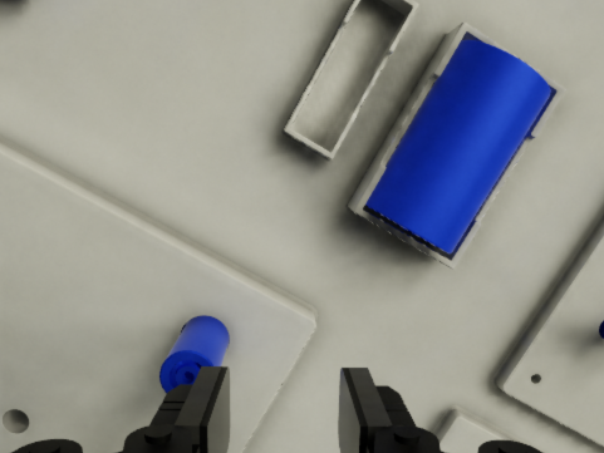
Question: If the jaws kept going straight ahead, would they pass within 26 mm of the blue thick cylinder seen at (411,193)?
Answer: no

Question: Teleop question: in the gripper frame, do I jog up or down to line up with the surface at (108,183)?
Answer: Go up.

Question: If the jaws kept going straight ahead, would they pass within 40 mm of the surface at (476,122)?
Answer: no

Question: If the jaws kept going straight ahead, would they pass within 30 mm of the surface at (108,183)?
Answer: no

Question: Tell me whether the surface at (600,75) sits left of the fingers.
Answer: no

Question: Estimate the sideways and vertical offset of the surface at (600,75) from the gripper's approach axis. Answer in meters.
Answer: Shift 0.109 m right and 0.090 m up.

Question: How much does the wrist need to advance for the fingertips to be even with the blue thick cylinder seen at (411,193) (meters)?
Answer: Close to 0.039 m.

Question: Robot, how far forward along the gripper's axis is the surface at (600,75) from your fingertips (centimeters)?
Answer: 7.1 cm more.

